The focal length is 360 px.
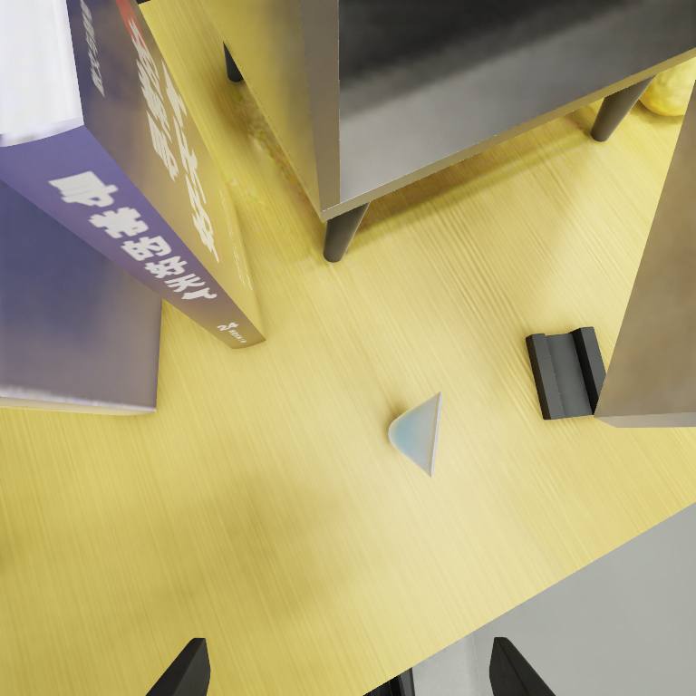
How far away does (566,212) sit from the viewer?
0.406 meters

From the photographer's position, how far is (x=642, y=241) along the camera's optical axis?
0.399 metres

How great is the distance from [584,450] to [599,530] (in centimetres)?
7.1

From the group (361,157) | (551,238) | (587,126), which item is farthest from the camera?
(587,126)

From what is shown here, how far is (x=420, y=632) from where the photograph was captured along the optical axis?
1.027 feet

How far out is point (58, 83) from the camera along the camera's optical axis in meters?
0.117

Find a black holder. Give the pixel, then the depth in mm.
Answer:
(575, 373), 357 mm

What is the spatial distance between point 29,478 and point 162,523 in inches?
5.25

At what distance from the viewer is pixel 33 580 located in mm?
318

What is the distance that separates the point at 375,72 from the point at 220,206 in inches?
6.40

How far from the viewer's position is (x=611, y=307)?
1.251ft

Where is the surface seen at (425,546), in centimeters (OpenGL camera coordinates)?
(7.0, -18.0, -32.8)

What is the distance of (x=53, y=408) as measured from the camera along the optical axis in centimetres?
24.7

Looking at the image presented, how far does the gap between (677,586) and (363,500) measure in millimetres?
1216

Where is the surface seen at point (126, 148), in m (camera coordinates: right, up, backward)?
(-0.084, 0.075, -0.137)

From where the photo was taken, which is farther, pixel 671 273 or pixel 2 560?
pixel 2 560

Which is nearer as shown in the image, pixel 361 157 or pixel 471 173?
pixel 361 157

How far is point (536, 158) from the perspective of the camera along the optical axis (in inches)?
16.58
